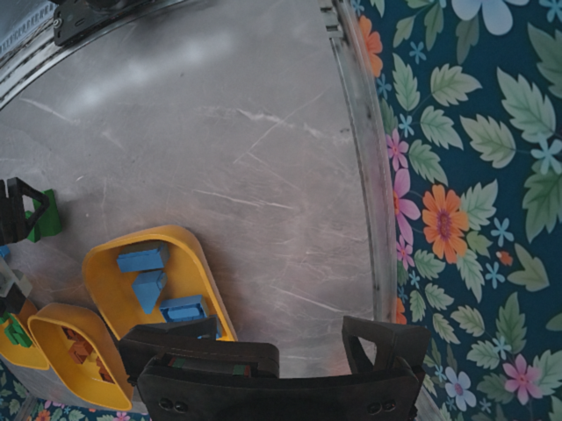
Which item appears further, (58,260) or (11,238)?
(58,260)

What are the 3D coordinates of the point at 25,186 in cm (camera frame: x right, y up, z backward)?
(-28.8, 2.7, -17.5)

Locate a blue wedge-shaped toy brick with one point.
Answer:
[144, 288]

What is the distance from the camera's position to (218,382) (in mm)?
67

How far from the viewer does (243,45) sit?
0.246 metres

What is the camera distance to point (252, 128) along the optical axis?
0.277 metres

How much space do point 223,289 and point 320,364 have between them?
249 mm

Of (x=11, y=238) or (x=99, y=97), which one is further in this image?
(x=99, y=97)

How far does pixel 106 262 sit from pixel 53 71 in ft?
0.937

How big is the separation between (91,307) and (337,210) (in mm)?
421

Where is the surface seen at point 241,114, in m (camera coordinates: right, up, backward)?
(-0.046, 0.110, -0.271)

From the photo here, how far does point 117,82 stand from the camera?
0.233 meters

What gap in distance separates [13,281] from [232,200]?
0.959 ft

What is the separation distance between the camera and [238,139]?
0.913 ft

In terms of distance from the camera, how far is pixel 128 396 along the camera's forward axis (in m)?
0.309

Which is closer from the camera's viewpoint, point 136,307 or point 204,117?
point 204,117

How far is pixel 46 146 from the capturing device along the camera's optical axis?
0.234 m

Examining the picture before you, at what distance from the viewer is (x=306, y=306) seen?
0.358 meters
